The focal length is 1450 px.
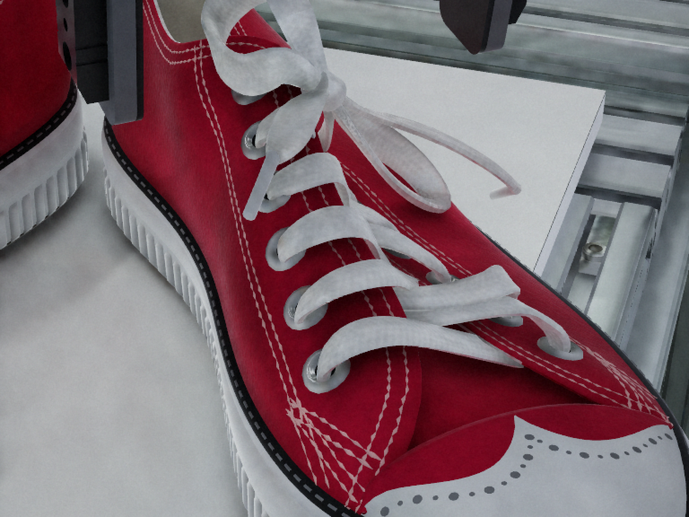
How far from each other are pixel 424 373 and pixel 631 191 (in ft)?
0.680

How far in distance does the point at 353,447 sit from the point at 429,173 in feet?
0.319

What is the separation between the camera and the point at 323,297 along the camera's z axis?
0.921ft

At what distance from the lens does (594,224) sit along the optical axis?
17.64 inches

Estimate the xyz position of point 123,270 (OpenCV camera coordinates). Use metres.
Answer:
(-0.060, 0.003, 0.395)

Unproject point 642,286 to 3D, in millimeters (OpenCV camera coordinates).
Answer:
(94, 9, 458)

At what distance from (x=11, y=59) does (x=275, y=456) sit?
158 mm

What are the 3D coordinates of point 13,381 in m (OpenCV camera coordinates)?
(-0.081, 0.030, 0.353)

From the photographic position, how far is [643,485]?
258mm

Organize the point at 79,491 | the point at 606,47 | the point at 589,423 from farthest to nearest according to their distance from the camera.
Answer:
the point at 606,47 → the point at 79,491 → the point at 589,423

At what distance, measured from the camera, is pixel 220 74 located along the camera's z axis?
12.61 inches

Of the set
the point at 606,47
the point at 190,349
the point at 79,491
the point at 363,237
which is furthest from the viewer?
the point at 606,47

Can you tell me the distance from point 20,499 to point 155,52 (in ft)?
0.387

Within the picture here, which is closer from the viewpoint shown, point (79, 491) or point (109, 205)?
point (79, 491)

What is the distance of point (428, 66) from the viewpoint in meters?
0.505

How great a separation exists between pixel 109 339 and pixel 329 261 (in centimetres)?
9.5

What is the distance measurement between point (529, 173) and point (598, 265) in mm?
36

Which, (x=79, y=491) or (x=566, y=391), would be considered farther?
(x=79, y=491)

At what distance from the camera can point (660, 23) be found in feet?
1.754

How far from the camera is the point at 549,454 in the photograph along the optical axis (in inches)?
10.26

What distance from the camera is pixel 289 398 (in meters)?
0.282

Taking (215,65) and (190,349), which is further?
(190,349)

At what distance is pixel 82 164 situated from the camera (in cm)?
42.5
